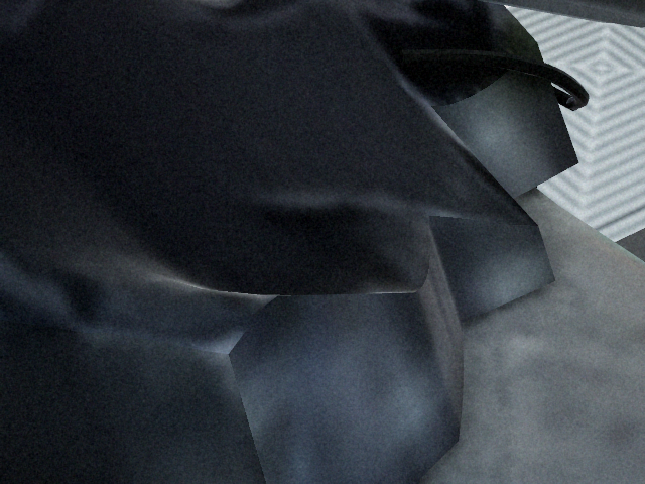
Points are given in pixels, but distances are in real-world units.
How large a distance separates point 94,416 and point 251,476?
0.034 metres

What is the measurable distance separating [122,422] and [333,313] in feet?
0.170

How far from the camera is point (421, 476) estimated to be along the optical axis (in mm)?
459

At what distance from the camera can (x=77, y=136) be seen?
46.7 cm

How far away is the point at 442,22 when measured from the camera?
53.5 cm

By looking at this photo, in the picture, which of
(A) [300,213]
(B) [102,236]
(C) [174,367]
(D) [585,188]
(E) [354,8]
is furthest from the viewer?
(D) [585,188]

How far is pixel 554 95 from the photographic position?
54.0 cm

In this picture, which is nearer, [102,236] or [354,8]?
[102,236]

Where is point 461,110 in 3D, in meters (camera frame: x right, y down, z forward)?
(0.035, -0.033, 0.524)

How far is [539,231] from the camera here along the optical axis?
0.506 m

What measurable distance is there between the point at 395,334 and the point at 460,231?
51 mm

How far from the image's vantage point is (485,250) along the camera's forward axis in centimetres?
49.9

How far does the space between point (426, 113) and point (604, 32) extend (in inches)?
67.50

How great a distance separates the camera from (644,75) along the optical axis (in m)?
2.137

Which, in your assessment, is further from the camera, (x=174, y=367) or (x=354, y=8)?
(x=354, y=8)

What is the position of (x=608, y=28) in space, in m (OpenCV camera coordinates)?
(0.302, -0.225, 2.205)

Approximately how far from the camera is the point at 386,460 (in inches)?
17.76

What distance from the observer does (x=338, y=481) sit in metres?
0.440

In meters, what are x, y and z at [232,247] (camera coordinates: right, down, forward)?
(-0.020, 0.001, 0.465)

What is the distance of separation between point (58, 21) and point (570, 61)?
1711mm

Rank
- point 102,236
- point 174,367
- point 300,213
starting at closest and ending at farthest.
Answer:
point 174,367 → point 102,236 → point 300,213

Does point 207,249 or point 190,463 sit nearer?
point 190,463

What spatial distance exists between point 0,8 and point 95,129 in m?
0.039
